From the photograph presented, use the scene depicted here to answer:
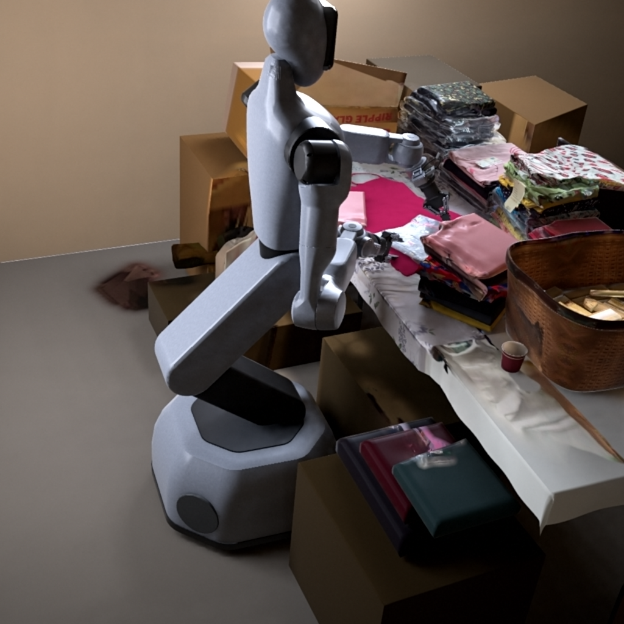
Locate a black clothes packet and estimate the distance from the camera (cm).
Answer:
(471, 114), 316.7 cm

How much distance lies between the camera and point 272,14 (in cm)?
200.7

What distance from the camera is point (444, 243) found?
239.1 cm

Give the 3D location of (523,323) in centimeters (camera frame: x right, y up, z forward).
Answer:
(53.5, -2.9, 225.4)

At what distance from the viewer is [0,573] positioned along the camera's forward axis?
245.5 cm

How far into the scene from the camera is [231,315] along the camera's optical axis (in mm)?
2340

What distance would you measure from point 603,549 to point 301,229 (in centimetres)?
143.4

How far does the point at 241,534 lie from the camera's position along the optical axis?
253.4 cm

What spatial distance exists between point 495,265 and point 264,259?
60.6 centimetres

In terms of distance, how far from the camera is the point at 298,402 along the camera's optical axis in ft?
8.594

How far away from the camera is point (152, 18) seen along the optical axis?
3541 millimetres

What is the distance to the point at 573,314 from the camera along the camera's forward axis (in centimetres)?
204.0

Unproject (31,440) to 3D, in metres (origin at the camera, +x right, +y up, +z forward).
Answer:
(-0.916, -0.421, 2.911)

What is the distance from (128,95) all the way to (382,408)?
6.156 ft

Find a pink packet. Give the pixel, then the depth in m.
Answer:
[481,259], 2.335 m

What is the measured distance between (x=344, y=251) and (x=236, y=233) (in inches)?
48.92

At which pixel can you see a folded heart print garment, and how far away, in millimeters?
(595, 171), 2706 millimeters

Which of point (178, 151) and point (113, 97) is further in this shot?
point (178, 151)

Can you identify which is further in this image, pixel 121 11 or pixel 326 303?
pixel 121 11

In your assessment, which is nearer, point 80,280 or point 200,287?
point 200,287

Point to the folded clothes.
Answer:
[557,192]
